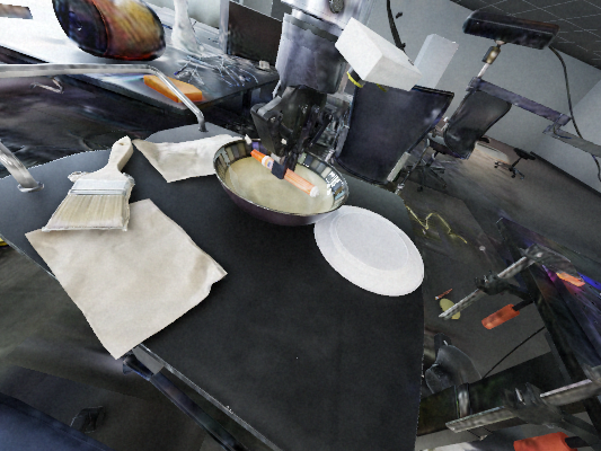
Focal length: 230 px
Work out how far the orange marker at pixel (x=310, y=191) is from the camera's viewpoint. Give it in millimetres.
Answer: 314 mm
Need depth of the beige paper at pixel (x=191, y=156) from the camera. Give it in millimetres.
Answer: 409 mm
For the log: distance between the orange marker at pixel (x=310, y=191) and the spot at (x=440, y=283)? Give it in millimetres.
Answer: 1483 mm
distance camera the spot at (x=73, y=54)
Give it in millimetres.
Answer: 985 mm
